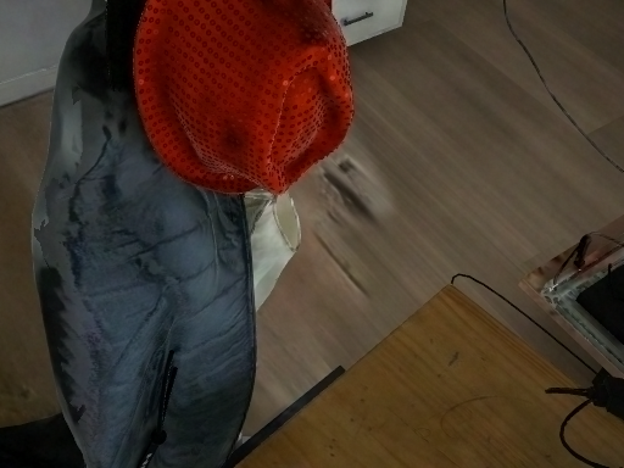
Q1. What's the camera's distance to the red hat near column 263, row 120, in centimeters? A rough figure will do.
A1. Approximately 58cm

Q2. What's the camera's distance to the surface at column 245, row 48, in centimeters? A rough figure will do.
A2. Approximately 57cm

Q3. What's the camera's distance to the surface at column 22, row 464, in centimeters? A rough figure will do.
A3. Approximately 175cm

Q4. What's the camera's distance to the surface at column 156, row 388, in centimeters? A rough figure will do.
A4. Approximately 95cm

